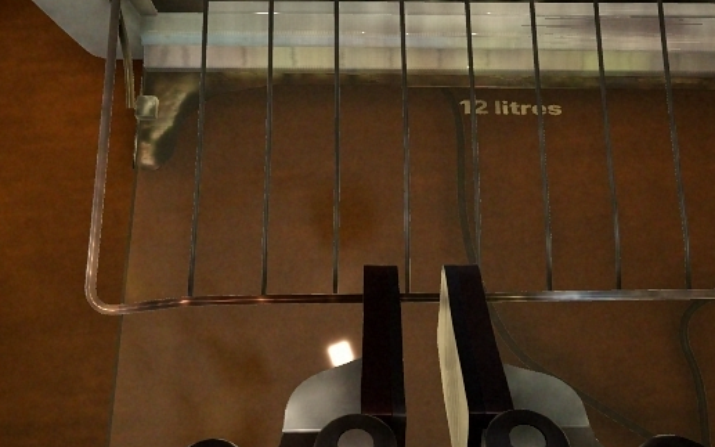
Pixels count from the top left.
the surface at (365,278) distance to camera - 12 cm.
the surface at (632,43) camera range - 24 cm.
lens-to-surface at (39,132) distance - 27 cm.
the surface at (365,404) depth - 10 cm.
